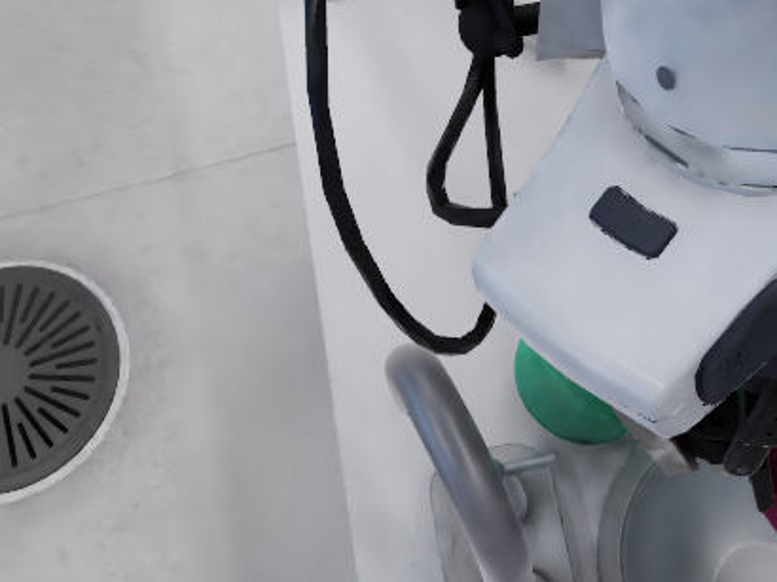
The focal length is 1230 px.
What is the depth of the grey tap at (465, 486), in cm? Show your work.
Actual size ~ 1.9 cm
Edge pixels: (447, 495), (498, 471)
Size in the image = sqrt((498 - 447)**2 + (495 - 471)**2) = 56 px
Depth = focal length * actual size / size in the image = 1230 * 1.9 / 56 = 41.7 cm
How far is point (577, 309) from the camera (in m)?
0.27
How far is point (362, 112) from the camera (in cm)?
67.4
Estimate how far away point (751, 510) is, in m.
0.62
